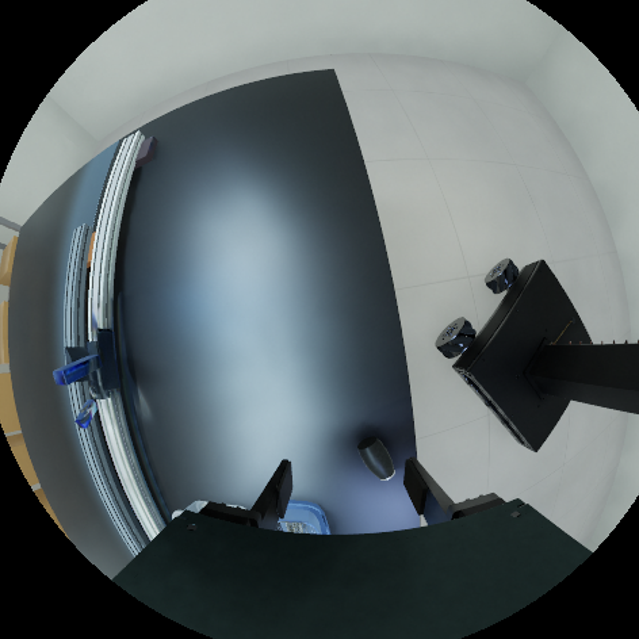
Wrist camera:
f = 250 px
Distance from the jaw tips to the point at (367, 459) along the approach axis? Close to 6.3cm.
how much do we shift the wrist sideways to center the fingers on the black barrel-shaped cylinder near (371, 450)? Roughly 2.4cm right for the black barrel-shaped cylinder near (371, 450).
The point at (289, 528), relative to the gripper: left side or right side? It's left for the point at (289, 528).
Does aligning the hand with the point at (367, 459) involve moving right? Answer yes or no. Yes.
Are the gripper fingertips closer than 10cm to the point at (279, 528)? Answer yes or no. No.
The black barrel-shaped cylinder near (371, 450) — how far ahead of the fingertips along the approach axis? 6.2cm forward.
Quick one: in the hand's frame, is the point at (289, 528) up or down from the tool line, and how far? The up/down offset of the point at (289, 528) from the tool axis, in the tool frame, is 14.0cm down.
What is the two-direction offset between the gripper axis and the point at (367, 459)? The alignment correction needed for the point at (367, 459) in the gripper's own frame is 2.1cm right and 2.1cm down.
